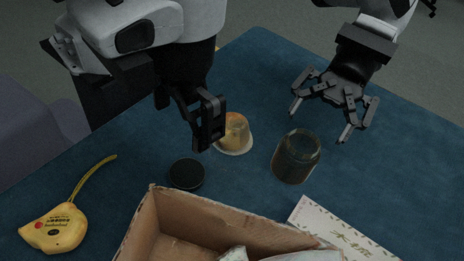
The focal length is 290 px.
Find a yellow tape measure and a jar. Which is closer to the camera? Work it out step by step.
Yellow tape measure: pixel (59, 238), depth ~ 40.3 cm
Jar: pixel (302, 148), depth ~ 58.0 cm
Compare the depths: 40.3 < 58.0
Closer to the camera: yellow tape measure
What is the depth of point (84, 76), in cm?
63.7
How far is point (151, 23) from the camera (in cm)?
21.4
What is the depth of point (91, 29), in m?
0.206
